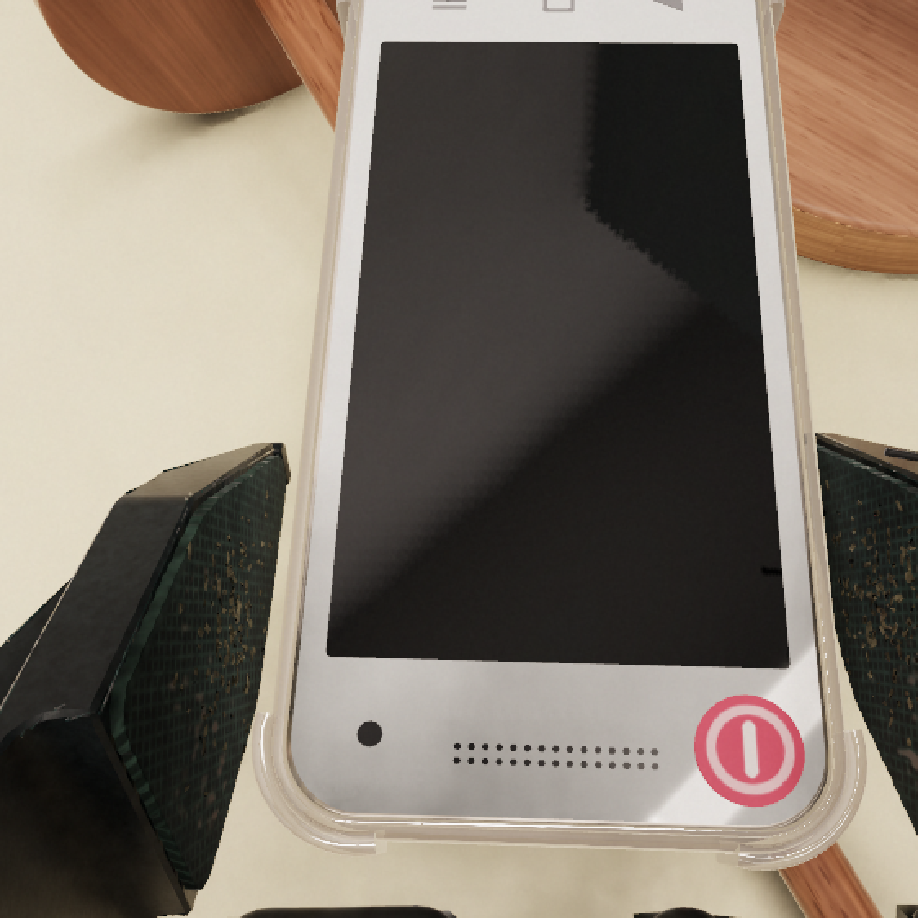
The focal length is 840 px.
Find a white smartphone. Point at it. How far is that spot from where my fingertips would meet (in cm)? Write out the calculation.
Where the fingertips would meet: at (542, 453), depth ~ 10.8 cm
White smartphone: at (597, 342), depth ~ 10.5 cm
Ahead = object depth - fingertip depth = 10.5 - 10.8 = -0.3 cm
Right of the fingertips ~ 0.7 cm
Down from the fingertips ~ -1.4 cm
Distance = sqrt(ahead**2 + right**2 + down**2) = sqrt((-0.3)**2 + 0.7**2 + (-1.4)**2) = 1.6 cm
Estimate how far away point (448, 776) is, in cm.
8.9
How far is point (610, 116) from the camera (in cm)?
11.6
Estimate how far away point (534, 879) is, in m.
0.163
